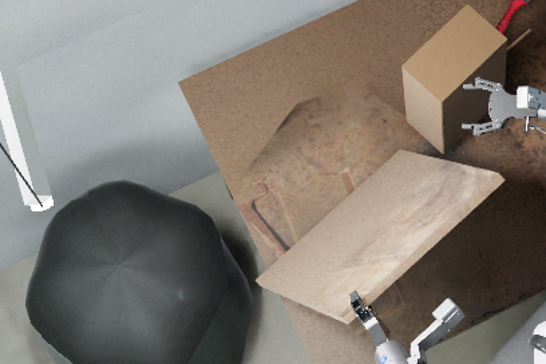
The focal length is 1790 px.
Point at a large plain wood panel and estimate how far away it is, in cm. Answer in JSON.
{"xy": [406, 210], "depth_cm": 356.1}
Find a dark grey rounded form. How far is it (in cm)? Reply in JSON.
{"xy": [149, 273], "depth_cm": 394.5}
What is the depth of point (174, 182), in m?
4.57
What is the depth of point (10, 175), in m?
4.09
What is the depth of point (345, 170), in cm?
389.6
